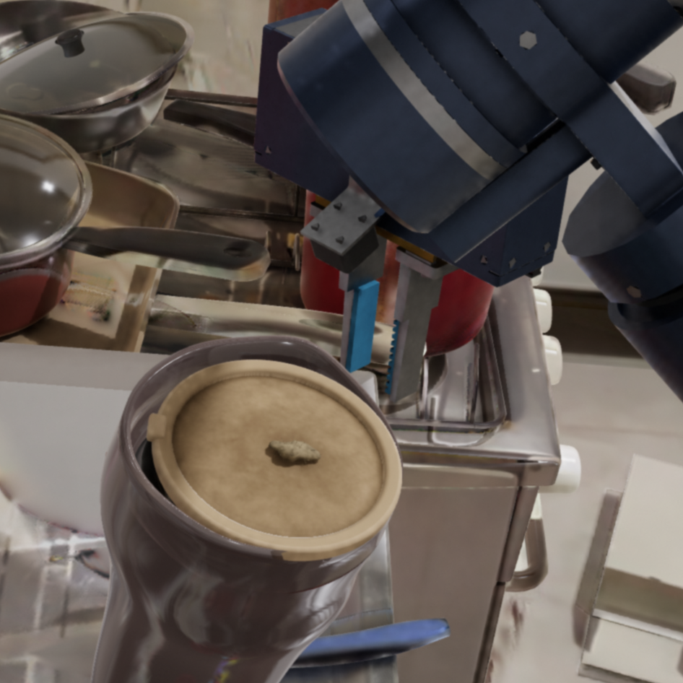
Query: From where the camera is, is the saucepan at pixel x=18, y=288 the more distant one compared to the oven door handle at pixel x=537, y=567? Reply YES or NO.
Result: NO
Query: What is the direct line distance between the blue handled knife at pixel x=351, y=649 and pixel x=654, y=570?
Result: 1.39 m
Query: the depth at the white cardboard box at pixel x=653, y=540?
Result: 2.42 m
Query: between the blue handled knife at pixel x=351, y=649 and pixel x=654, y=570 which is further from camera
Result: Pixel x=654, y=570
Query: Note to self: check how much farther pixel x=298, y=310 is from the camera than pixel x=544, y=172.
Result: 0.68 m
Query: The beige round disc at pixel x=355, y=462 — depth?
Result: 0.76 m
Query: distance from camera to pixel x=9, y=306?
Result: 1.29 m
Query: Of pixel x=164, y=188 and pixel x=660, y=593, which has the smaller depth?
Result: Pixel x=164, y=188
